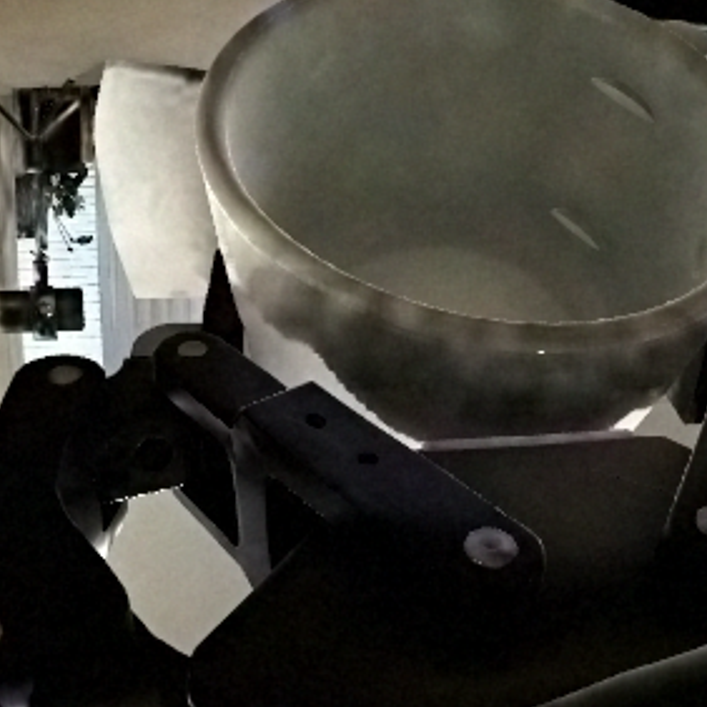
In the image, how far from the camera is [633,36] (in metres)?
0.130

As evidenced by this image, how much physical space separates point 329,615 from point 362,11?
4.24 inches

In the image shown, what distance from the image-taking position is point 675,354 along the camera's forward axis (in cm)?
9.6

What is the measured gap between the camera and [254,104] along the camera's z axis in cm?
12.8

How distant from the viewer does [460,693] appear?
6.8 cm

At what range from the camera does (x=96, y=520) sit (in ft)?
0.335

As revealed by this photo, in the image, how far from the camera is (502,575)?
7.2 centimetres

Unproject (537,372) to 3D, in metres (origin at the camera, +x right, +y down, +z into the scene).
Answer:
(0.021, 0.002, 0.090)

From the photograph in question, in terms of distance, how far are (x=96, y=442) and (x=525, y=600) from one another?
6.5 centimetres

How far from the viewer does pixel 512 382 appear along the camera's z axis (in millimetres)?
92

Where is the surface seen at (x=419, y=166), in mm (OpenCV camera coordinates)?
(15, -41, 170)

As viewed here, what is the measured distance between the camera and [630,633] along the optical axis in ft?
0.239

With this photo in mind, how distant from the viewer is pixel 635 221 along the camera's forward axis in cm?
15.1

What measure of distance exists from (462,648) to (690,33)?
12.7cm

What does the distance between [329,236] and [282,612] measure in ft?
0.354

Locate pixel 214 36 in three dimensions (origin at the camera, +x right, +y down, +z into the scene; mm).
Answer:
(-139, -317, 737)
